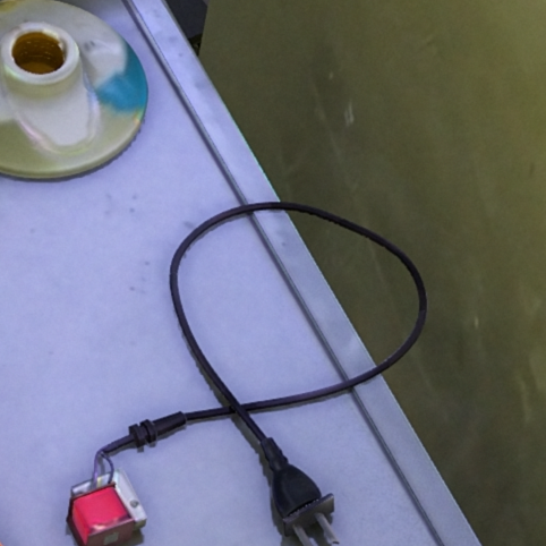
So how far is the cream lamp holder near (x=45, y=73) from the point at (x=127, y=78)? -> 4.2 centimeters.
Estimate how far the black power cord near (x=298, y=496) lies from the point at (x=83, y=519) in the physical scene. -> 10.0 centimeters.
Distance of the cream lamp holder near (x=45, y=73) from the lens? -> 121.7 centimeters.
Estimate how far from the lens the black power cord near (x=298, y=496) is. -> 108.9 centimeters.
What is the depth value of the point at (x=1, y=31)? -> 122.3 centimeters.
